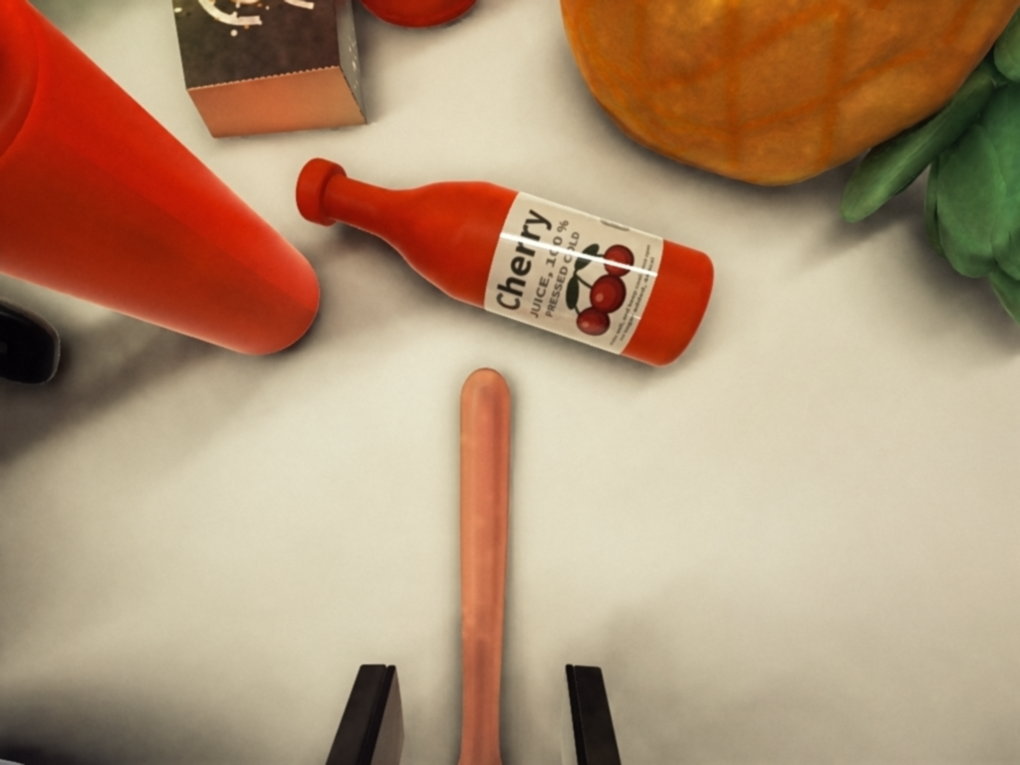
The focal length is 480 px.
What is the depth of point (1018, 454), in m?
0.141
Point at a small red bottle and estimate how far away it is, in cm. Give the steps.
Position in the image: (474, 235)
Opposite edges: (296, 181), (703, 317)
Size in pixels = sqrt((703 - 296)**2 + (317 - 181)**2) = 429 px
Real size ~ 10.7 cm
Distance from the camera = focal length * real size / size in pixels = 480 * 10.7 / 429 = 12.0 cm
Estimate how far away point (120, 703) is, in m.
0.130
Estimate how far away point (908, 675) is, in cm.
13.3
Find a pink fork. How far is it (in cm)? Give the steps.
Position in the image: (479, 449)
Opposite edges: (460, 566), (505, 566)
Size in pixels = 505 - 460 = 45 px
Real size ~ 1.3 cm
Distance from the camera = focal length * real size / size in pixels = 480 * 1.3 / 45 = 13.9 cm
